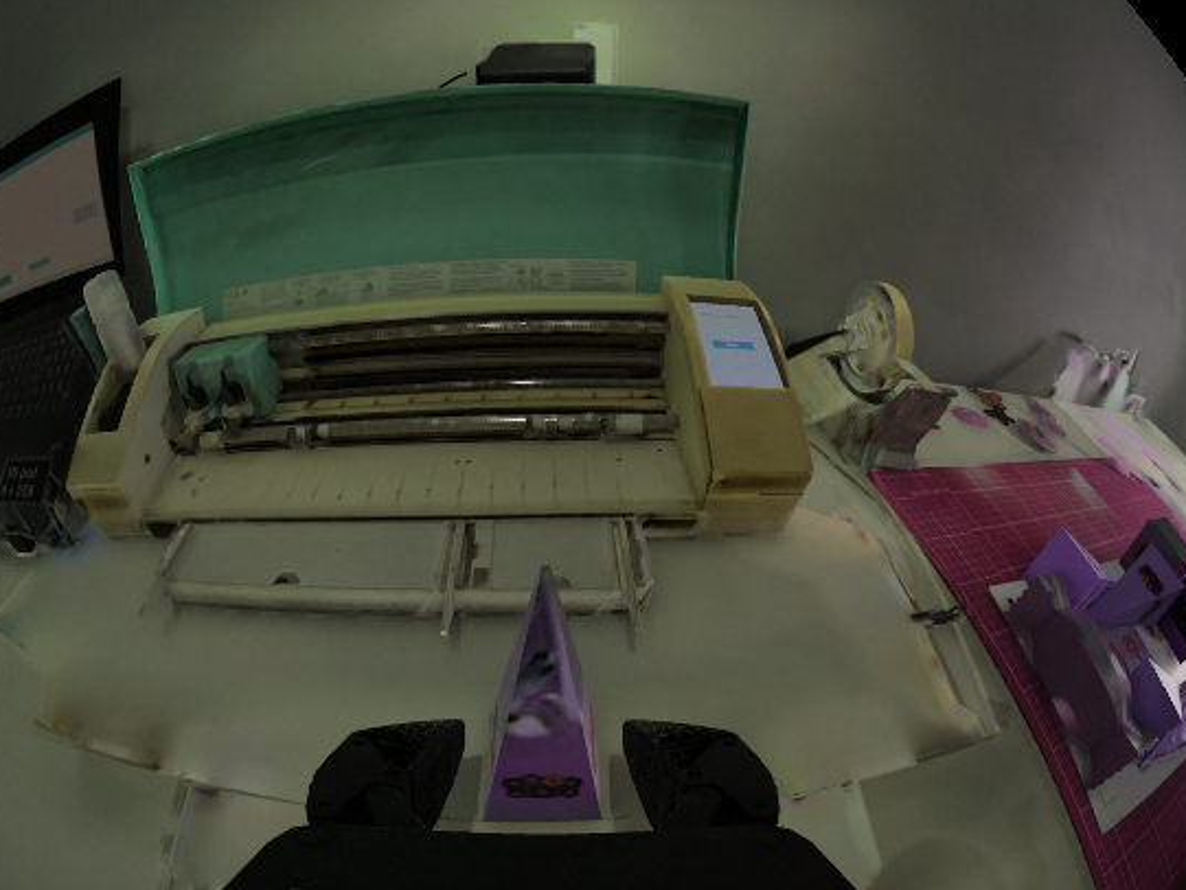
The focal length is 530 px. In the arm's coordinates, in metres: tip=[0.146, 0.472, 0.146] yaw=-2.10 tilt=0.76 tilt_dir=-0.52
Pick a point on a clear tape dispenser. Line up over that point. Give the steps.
Clear tape dispenser: at (895, 430)
Spot straight below the gripper: (545, 781)
Error right in the image ≈ 0.304 m
Error up in the image ≈ 0.247 m
Image right, in the arm's axes = (cos(yaw), sin(yaw)) = (cos(-2.10), sin(-2.10)) = (-0.505, -0.863)
Image up, in the arm's axes = (-sin(yaw), cos(yaw)) = (0.863, -0.505)
Move = error right · image right + error up · image up = 0.304 · (-0.505, -0.863) + 0.247 · (0.863, -0.505) = (0.060, -0.387) m
Target = tip + move = (0.146, 0.472) + (0.060, -0.387) = (0.206, 0.085) m
Length of the move = √(0.060² + (-0.387)²) = 0.392 m
Lined up already (within 0.02 m)? 0.392 ≥ 0.02, so no
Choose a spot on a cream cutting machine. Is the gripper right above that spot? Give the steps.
Cream cutting machine: at (419, 354)
Spot straight below the gripper: (545, 781)
Error right in the image ≈ -0.105 m
Error up in the image ≈ 0.312 m
Image right, in the arm's axes = (cos(yaw), sin(yaw)) = (cos(-2.10), sin(-2.10)) = (-0.505, -0.863)
Image up, in the arm's axes = (-sin(yaw), cos(yaw)) = (0.863, -0.505)
Move = error right · image right + error up · image up = -0.105 · (-0.505, -0.863) + 0.312 · (0.863, -0.505) = (0.322, -0.067) m
Target = tip + move = (0.146, 0.472) + (0.322, -0.067) = (0.468, 0.405) m
Length of the move = √(0.322² + (-0.067)²) = 0.329 m
Lined up (within 0.02 m)? 0.329 ≥ 0.02, so no
